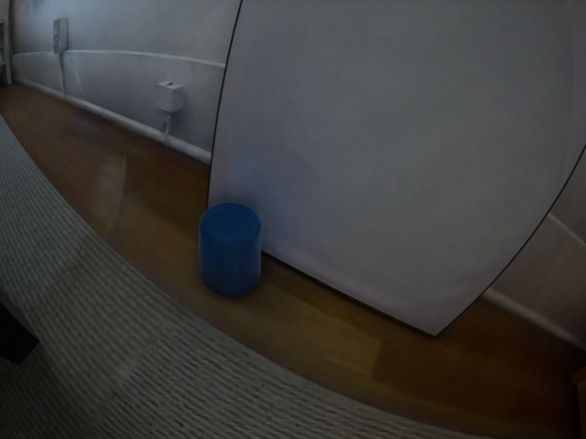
Now find how far the blue cylinder at x=239, y=222 is from pixel x=431, y=113.
A: 0.731 meters
B: 0.198 meters
C: 0.380 meters
D: 1.403 meters
=> B: 0.198 meters
So how much further back is pixel x=144, y=312 than pixel x=431, y=113, then?
A: 0.062 meters
B: 0.031 meters
C: 0.016 meters
=> A: 0.062 meters
Which has the larger distance to the camera, the blue cylinder at x=239, y=222 or pixel x=188, y=242?
A: pixel x=188, y=242
B: the blue cylinder at x=239, y=222
=> A: pixel x=188, y=242
Give the range difference of pixel x=168, y=239 relative to pixel x=248, y=315.
A: 0.048 meters
B: 0.009 meters
C: 0.015 meters
D: 0.027 meters
=> A: 0.048 meters
